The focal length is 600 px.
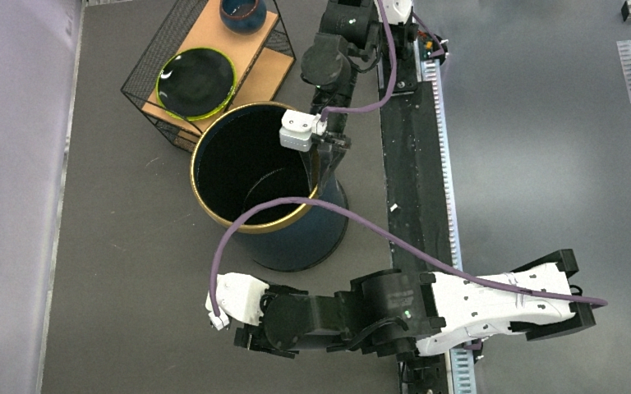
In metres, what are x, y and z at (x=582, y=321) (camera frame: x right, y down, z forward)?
(0.301, 0.140, 0.672)

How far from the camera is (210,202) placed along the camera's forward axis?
1031 millimetres

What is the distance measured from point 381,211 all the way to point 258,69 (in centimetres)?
42.9

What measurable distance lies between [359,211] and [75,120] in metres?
0.697

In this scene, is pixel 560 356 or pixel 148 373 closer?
pixel 560 356

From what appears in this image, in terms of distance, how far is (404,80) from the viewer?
4.096ft

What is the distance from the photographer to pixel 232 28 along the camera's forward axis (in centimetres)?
113.5

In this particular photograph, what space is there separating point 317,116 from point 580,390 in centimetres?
68.4

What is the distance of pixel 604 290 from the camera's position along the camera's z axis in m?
1.079

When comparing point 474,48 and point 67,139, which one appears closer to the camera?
point 474,48

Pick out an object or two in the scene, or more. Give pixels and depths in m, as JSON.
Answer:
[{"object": "black plate", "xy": [200, 70], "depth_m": 1.147}, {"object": "green plate", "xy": [217, 109], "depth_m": 1.110}, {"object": "wooden rack", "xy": [253, 68], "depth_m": 1.332}]

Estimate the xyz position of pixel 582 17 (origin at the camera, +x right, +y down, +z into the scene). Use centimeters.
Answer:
(56.1, -37.8, 125.8)

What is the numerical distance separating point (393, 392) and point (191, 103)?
2.131 feet

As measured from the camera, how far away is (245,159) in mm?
1150

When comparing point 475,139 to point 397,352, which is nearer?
point 397,352

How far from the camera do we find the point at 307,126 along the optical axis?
788mm

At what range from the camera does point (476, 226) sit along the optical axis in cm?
115.1

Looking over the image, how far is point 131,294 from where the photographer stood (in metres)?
1.220
